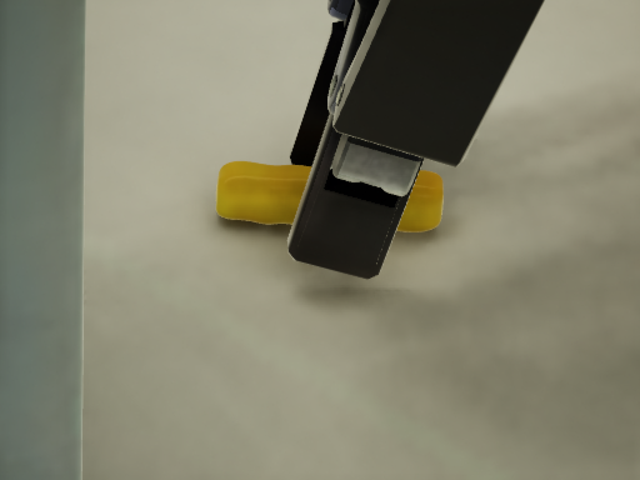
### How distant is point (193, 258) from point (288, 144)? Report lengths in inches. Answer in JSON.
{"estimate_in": 2.3}

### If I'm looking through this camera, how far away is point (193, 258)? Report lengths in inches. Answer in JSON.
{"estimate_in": 17.7}

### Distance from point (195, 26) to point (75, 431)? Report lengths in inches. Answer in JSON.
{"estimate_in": 10.8}

